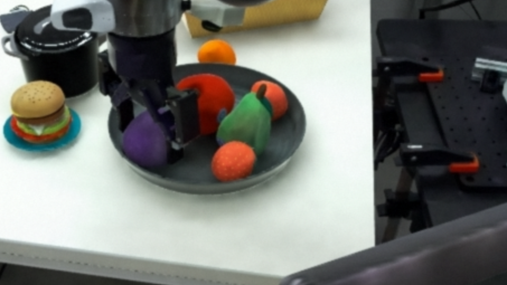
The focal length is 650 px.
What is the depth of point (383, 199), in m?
1.856
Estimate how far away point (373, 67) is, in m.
2.092
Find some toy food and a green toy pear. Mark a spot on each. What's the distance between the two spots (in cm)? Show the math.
Toy food: pixel (37, 98), depth ≈ 80.5 cm
Green toy pear: pixel (245, 127), depth ≈ 77.1 cm
Gap across the image ≈ 25.8 cm
Depth gap = 80.5 - 77.1 = 3.4 cm
Straight-line distance = √(gap across the image² + depth gap²) = √(25.8² + 3.4²) = 26.0 cm
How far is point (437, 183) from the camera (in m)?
0.851
